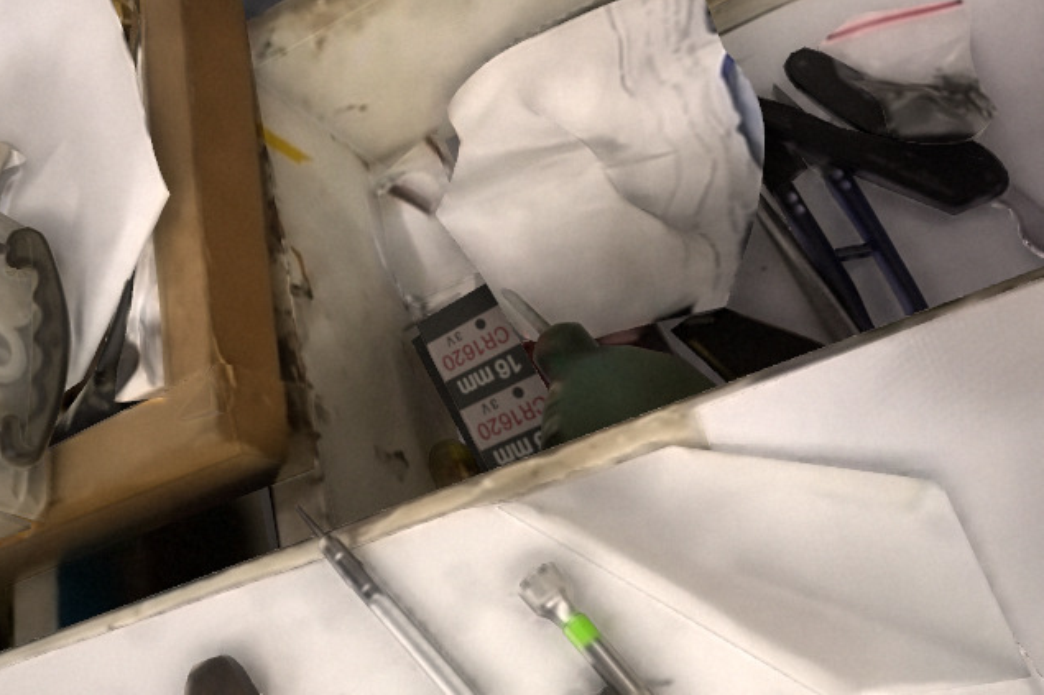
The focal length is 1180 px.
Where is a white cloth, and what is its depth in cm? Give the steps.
Position in the image: (625, 237)
Edges: (458, 244), (761, 114)
Span in the image = √((761 - 458)² + (244 - 114)²) = 330 px
True span ≈ 10.3 cm
Distance = focal length × true span / span in the image = 1180 × 10.3 / 330 = 36.8 cm
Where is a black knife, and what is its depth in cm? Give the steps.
Position in the image: (832, 84)
Edges: (828, 116), (860, 74)
Span in the image = √((860 - 828)² + (116 - 74)²) = 53 px
True span ≈ 1.5 cm
Distance = focal length × true span / span in the image = 1180 × 1.5 / 53 = 33.4 cm
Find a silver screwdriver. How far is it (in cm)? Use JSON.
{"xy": [346, 559], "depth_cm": 20.5}
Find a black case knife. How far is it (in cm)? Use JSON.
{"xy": [972, 181], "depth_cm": 33.3}
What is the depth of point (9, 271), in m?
0.318
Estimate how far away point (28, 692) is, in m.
0.237
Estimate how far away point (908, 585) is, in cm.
16.2
